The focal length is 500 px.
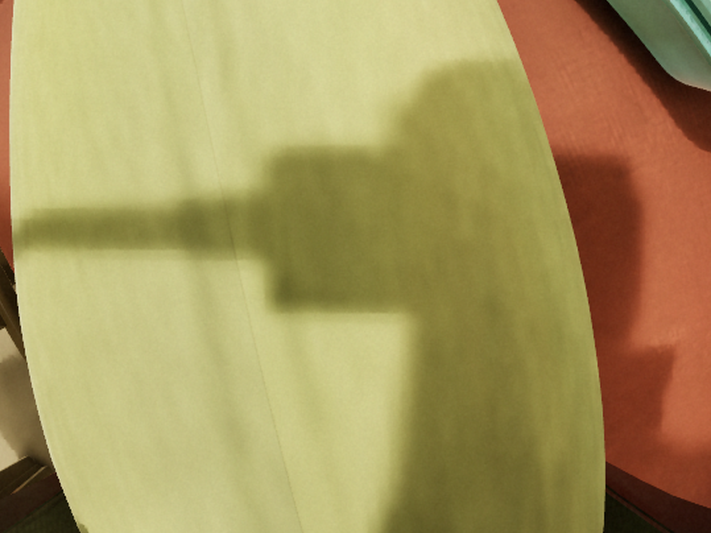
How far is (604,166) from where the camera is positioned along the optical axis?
0.135 metres

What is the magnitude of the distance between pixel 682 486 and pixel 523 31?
194 millimetres

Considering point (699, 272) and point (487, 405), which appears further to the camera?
point (699, 272)

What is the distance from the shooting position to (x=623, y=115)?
0.130 m

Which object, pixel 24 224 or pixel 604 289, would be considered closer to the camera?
pixel 24 224

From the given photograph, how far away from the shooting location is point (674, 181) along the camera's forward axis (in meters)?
0.135

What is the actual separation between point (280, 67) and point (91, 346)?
0.038m

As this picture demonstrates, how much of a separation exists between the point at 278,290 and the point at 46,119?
3.9 centimetres

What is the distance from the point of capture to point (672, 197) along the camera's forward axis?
13.7 centimetres

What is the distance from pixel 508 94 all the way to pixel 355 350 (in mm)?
35

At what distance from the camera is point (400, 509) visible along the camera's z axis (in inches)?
1.85

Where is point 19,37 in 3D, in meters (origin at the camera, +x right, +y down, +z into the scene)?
(-0.053, -0.036, 0.059)

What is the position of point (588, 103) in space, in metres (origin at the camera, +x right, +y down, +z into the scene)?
(0.070, -0.047, 0.130)

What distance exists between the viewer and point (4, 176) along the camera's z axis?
0.457 feet

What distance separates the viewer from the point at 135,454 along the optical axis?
5.0 cm

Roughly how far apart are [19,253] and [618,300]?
16.0 centimetres

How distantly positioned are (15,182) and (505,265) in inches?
2.66

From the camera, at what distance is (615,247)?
0.142 m

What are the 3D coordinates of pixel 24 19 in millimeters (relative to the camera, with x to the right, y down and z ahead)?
(-51, -38, 57)

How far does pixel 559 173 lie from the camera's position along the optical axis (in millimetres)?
136

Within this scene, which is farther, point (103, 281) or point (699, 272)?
point (699, 272)
